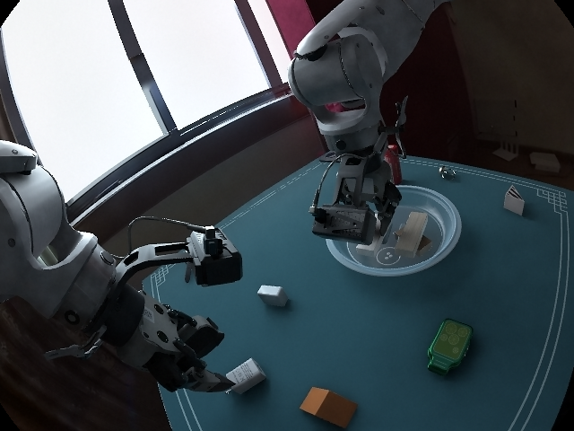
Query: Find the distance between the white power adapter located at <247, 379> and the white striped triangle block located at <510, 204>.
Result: 19.8 inches
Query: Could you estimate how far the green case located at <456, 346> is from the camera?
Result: 7.0 inches
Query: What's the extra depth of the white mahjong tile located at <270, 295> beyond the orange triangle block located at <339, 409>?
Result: 6.2 inches
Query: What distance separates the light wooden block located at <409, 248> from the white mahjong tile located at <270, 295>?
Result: 8.4 inches
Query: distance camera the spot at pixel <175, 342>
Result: 6.5 inches
